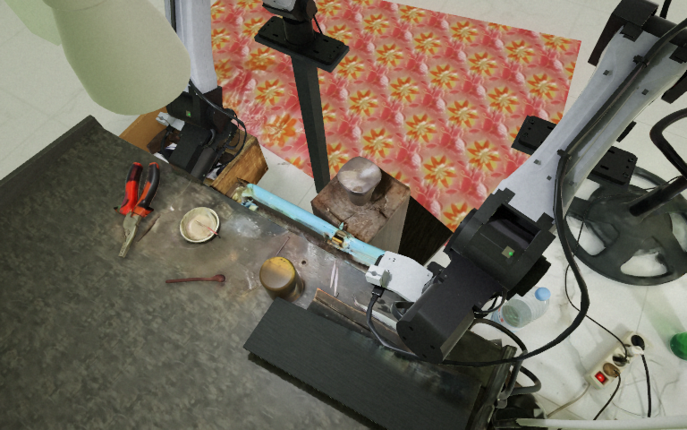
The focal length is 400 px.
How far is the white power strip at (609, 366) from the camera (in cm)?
123.5
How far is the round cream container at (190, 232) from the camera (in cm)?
70.0
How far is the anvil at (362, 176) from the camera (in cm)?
76.0
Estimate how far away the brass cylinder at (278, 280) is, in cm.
58.9
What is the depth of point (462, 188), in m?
1.520
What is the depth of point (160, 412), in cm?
59.9
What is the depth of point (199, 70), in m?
0.601
